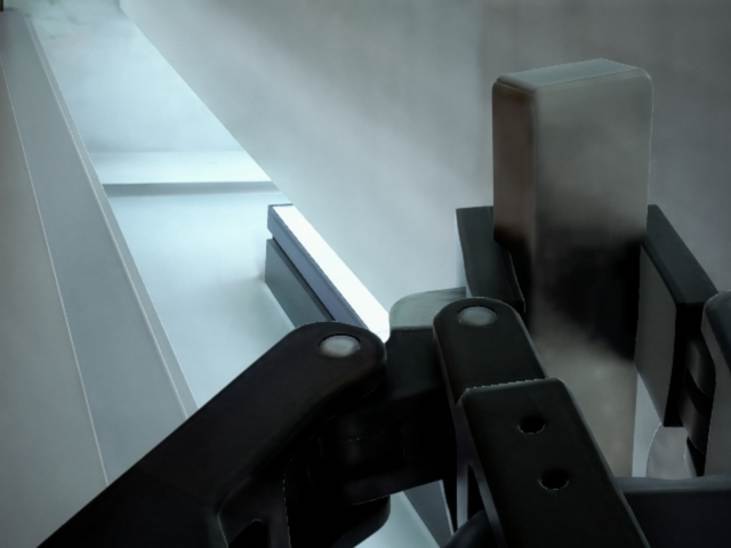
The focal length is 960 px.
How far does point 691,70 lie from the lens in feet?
0.653

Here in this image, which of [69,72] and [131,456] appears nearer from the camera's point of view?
[131,456]

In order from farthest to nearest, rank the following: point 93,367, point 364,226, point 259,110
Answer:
point 259,110, point 364,226, point 93,367

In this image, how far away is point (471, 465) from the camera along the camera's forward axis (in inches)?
4.02

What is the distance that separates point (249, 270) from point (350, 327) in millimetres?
750

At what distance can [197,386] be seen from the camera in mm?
679

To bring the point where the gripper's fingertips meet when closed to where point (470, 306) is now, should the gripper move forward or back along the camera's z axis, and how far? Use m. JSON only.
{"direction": "back", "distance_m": 0.043}

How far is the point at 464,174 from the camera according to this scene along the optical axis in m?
0.313

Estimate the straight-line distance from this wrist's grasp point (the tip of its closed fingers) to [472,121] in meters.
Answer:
0.135

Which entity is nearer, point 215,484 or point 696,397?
point 215,484

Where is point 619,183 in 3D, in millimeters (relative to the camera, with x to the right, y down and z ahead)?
(38, -14, 145)

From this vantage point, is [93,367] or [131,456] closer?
[131,456]

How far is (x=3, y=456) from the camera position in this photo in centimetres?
29.5

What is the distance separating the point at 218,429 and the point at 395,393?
2.5 centimetres

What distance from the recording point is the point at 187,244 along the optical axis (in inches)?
35.55

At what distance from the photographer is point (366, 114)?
0.387m

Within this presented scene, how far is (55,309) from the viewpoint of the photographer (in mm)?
382

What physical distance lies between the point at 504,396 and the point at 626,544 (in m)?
0.024

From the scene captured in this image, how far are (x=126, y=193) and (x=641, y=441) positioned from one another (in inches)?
32.32

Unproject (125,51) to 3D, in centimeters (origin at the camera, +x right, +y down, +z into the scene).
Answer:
(-25.8, -23.9, 103.5)

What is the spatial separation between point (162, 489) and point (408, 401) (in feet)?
0.115

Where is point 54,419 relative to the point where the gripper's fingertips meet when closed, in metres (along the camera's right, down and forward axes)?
(-0.135, 0.050, 0.143)

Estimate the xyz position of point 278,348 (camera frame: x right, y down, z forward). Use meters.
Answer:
(-0.011, 0.009, 0.122)

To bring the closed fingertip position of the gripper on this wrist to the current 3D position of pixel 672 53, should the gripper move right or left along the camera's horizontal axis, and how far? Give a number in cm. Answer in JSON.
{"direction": "right", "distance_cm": 3.2}

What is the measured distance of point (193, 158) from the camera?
1.088 metres

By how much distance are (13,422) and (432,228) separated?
157 mm

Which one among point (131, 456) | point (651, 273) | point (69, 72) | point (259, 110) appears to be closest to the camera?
point (651, 273)
